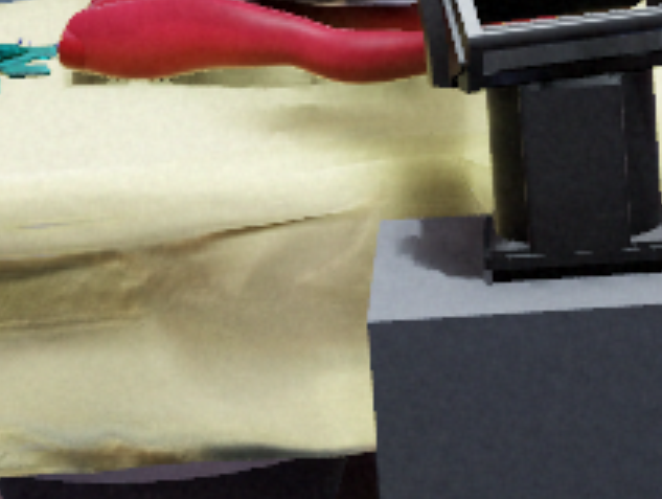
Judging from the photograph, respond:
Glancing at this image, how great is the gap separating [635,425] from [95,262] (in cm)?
29.9

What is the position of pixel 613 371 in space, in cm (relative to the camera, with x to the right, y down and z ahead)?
(9.2, 4.0, 169.9)

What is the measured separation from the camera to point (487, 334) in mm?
1698

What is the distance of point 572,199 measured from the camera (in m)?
1.726

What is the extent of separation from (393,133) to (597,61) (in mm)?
245

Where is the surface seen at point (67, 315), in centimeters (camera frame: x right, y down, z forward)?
(-9.8, 2.5, 194.1)

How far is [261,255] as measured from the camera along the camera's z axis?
1936 millimetres

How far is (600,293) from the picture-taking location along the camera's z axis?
1712mm

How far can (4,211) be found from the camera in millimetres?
1924

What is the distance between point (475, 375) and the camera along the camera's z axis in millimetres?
1701

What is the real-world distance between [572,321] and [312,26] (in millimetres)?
381

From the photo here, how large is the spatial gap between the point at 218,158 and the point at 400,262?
0.188 m

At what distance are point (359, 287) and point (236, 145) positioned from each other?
0.239 feet

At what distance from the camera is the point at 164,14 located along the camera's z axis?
6.787 feet

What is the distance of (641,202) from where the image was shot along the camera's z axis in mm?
1738

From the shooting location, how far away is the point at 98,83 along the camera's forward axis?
6.863 ft

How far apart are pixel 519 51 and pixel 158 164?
23.6cm

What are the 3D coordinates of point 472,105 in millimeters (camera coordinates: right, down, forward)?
(54, -56, 1999)
